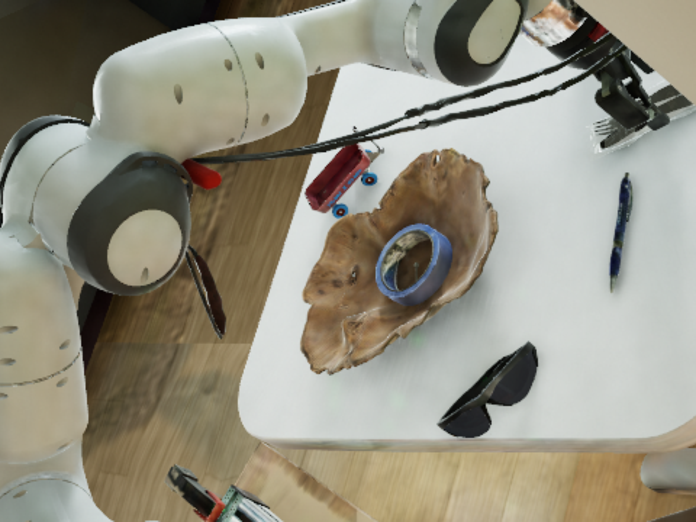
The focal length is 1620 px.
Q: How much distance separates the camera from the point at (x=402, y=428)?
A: About 6.0 ft.
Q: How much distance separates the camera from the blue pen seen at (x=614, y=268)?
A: About 5.5 ft.
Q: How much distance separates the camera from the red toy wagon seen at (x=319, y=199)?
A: About 6.9 ft.
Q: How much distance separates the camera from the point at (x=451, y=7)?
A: About 4.9 ft.
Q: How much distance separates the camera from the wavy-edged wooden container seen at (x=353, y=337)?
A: About 6.2 ft.
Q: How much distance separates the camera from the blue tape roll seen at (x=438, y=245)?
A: About 6.1 ft.
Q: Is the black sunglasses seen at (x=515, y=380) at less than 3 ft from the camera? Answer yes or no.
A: No.
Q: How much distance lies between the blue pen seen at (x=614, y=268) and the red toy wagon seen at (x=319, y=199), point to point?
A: About 1.7 ft.
